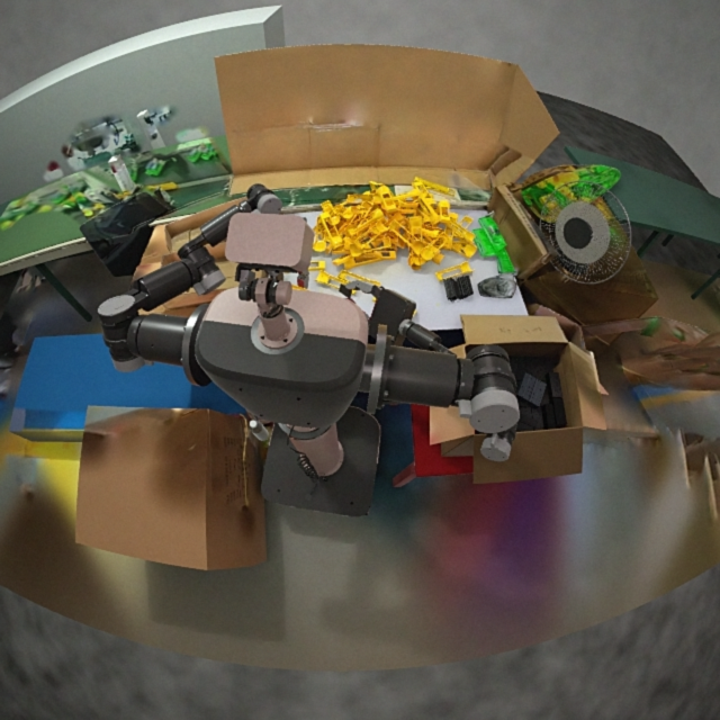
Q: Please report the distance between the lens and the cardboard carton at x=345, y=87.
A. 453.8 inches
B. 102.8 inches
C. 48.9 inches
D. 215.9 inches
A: C
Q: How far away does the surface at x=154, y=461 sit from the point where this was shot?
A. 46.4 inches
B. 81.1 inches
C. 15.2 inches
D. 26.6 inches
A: A
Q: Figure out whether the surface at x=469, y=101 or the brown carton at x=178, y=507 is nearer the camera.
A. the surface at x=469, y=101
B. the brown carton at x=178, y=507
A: B
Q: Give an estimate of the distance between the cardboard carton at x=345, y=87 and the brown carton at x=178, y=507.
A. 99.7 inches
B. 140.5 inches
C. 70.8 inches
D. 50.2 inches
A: C
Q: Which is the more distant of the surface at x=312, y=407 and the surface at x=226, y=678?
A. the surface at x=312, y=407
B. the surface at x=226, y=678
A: B
